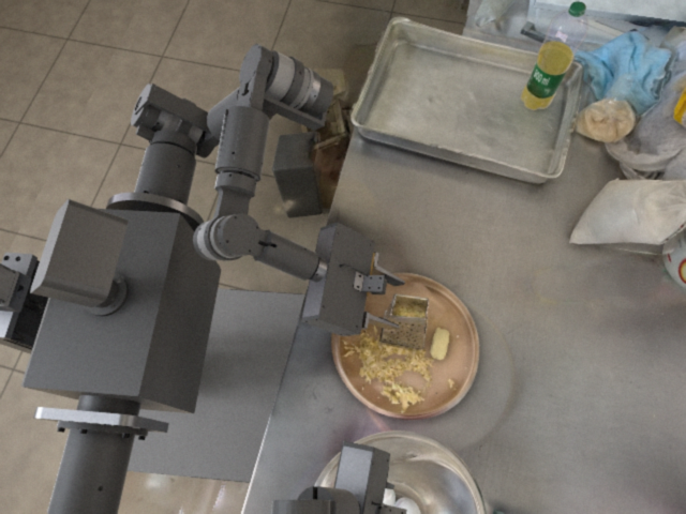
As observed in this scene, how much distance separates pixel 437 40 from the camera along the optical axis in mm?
1241

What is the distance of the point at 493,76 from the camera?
4.064 ft

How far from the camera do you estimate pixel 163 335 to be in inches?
30.81

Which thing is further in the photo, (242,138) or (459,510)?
(459,510)

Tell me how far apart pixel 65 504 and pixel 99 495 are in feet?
0.137

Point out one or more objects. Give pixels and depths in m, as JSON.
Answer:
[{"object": "round beige plate", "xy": [453, 318], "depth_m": 1.012}, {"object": "silver metal box grater", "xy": [415, 323], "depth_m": 0.881}, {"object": "metal baking tray", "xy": [429, 82], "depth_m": 1.241}, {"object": "oil bottle", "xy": [549, 63], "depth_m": 1.059}]

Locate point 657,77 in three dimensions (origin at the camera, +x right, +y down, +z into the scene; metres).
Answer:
(0.645, -0.368, 1.054)

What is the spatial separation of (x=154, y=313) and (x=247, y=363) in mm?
784

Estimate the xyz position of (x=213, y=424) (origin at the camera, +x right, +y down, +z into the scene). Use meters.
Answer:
(-0.363, 0.472, 1.446)

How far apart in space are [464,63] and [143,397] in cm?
103.5

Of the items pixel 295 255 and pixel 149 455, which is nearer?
pixel 295 255

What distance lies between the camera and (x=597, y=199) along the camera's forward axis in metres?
1.046

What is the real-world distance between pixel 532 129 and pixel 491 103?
113mm

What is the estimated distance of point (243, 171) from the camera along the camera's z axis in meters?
0.735

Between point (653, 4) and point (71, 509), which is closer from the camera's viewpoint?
point (71, 509)

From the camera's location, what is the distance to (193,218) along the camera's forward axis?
89.3 centimetres

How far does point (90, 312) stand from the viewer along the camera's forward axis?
75.5cm

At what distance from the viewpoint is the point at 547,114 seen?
1190 millimetres
